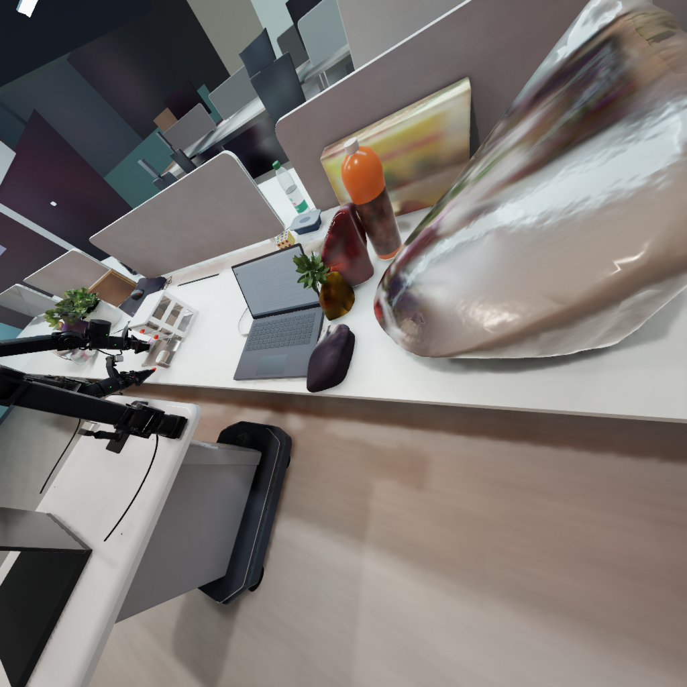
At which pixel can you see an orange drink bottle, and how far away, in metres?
[371, 184], 0.502 metres

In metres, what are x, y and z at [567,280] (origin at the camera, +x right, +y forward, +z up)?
(0.259, 0.260, 0.072)

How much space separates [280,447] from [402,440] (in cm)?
66.6

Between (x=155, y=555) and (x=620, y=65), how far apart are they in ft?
5.27

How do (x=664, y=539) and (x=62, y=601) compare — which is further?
(x=664, y=539)

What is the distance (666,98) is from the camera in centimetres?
23.2

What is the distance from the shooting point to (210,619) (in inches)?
44.01

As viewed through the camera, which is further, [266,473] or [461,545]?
[266,473]

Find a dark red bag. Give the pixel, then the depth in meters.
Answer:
(349, 250), 0.590 meters

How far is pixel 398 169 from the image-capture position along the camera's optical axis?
64.1cm

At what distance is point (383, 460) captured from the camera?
112.2 centimetres

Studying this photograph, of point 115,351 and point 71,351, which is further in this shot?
point 71,351

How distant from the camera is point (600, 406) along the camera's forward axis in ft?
1.15

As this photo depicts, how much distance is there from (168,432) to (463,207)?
3.137 feet

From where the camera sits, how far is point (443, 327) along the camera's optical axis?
38.1 centimetres

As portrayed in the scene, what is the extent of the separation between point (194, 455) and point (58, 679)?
0.51m

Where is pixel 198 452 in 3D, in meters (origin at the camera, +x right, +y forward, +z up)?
(-0.594, 0.925, -0.448)

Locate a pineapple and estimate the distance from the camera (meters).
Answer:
[335,290], 0.598 meters

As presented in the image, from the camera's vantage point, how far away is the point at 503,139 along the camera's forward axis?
40.3cm

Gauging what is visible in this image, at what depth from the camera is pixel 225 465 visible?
1.08m
